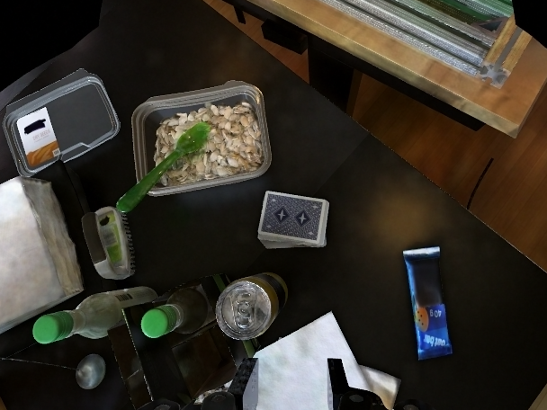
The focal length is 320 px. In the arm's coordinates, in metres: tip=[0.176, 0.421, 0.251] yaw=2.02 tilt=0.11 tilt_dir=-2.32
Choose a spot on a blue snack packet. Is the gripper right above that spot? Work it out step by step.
Blue snack packet: pixel (426, 316)
Where the gripper would land: (309, 301)
Error right in the picture ≈ 0.154 m
Error up in the picture ≈ -0.015 m
Picture right, in the arm's axes = (cos(yaw), sin(yaw)) = (cos(2.02), sin(2.02)) = (-0.434, 0.901)
Picture up, in the arm's axes = (-sin(yaw), cos(yaw)) = (-0.901, -0.434)
Move = error right × picture right + error up × picture up = 0.154 × (-0.434, 0.901) + (-0.015) × (-0.901, -0.434) = (-0.053, 0.145) m
Target = tip + move = (0.176, 0.421) + (-0.053, 0.145) = (0.123, 0.566) m
Length of the move = √((-0.053)² + 0.145²) = 0.154 m
Lined up (within 0.02 m)? 0.154 ≥ 0.02, so no
